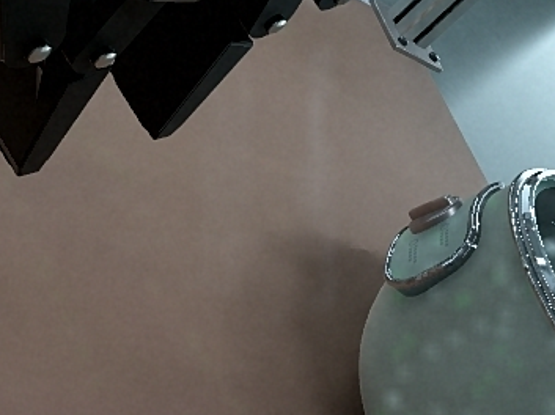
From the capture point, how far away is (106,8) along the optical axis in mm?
192

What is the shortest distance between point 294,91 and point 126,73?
1.945 ft

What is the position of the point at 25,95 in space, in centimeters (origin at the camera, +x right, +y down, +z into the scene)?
(-5.1, -2.3, 21.8)

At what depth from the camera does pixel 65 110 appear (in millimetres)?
217

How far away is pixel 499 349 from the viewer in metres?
0.550

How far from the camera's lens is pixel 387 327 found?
61.2cm

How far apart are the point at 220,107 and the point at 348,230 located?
12.3cm

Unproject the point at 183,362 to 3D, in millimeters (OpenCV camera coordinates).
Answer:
(-48, 78, 556)

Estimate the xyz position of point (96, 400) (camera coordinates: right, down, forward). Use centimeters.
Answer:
(-8.2, 8.7, 49.8)

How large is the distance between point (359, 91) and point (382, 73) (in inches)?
2.97

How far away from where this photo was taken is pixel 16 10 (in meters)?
0.171

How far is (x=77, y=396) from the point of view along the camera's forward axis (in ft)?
1.609

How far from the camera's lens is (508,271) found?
22.23 inches

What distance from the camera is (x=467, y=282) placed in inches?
22.80

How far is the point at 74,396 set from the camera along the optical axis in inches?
19.26
